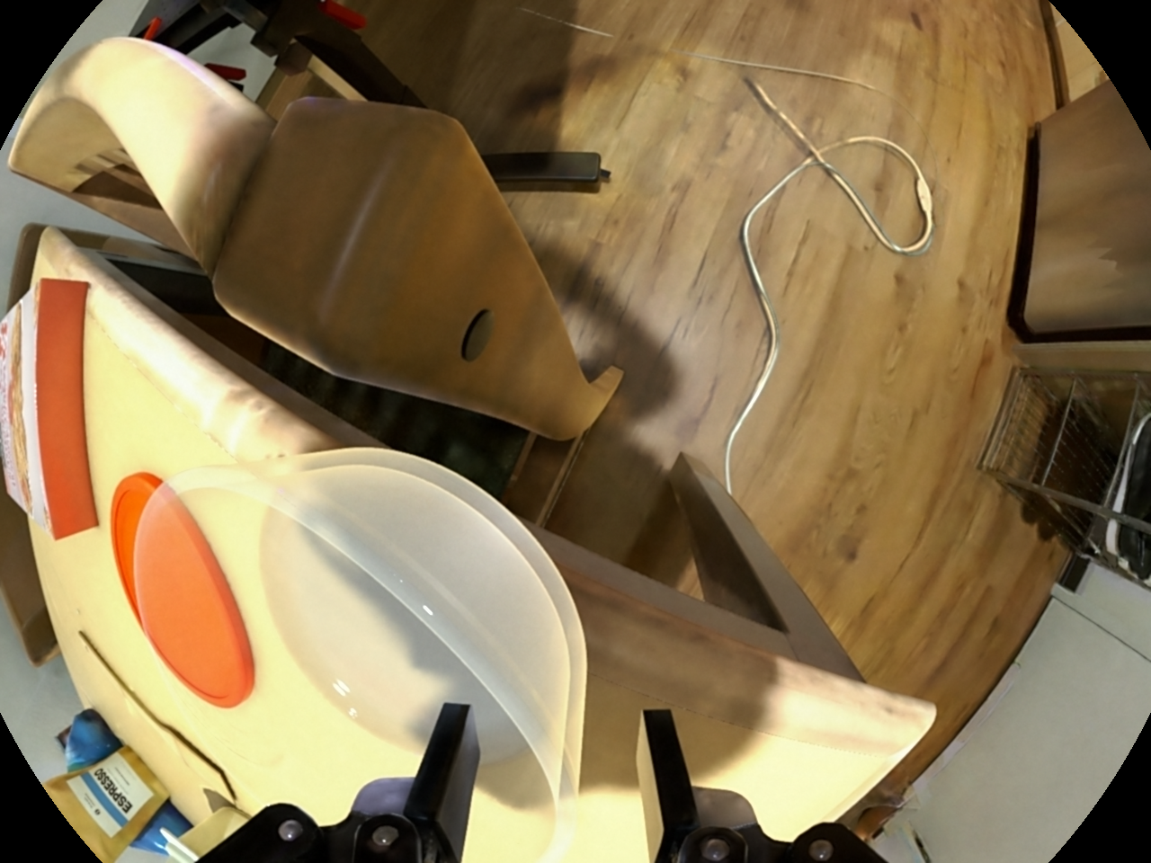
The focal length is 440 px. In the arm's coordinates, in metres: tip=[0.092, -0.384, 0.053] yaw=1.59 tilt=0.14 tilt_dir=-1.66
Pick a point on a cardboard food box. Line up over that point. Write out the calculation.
Cardboard food box: pixel (85, 511)
Spot straight below the gripper: (565, 697)
Error right in the picture ≈ -0.380 m
Error up in the picture ≈ 0.004 m
Picture right, in the arm's axes = (cos(yaw), sin(yaw)) = (cos(1.59), sin(1.59)) = (-0.019, 1.000)
Picture up, in the arm's axes = (-sin(yaw), cos(yaw)) = (-1.000, -0.019)
Move = error right × picture right + error up × picture up = -0.380 × (-0.019, 1.000) + 0.004 × (-1.000, -0.019) = (0.003, -0.380) m
Target = tip + move = (0.092, -0.384) + (0.003, -0.380) = (0.095, -0.764) m
Distance to move = √(0.003² + (-0.380)²) = 0.380 m
Lined up already (within 0.02 m)? 0.380 ≥ 0.02, so no
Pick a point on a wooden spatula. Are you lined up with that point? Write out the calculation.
Wooden spatula: pixel (218, 780)
Spot straight below the gripper: (565, 697)
Error right in the picture ≈ -0.326 m
Error up in the picture ≈ -0.251 m
Picture right, in the arm's axes = (cos(yaw), sin(yaw)) = (cos(1.59), sin(1.59)) = (-0.019, 1.000)
Picture up, in the arm's axes = (-sin(yaw), cos(yaw)) = (-1.000, -0.019)
Move = error right × picture right + error up × picture up = -0.326 × (-0.019, 1.000) + (-0.251) × (-1.000, -0.019) = (0.257, -0.321) m
Target = tip + move = (0.092, -0.384) + (0.257, -0.321) = (0.349, -0.705) m
Distance to move = √(0.257² + (-0.321)²) = 0.411 m
Lined up (within 0.02 m)? 0.411 ≥ 0.02, so no
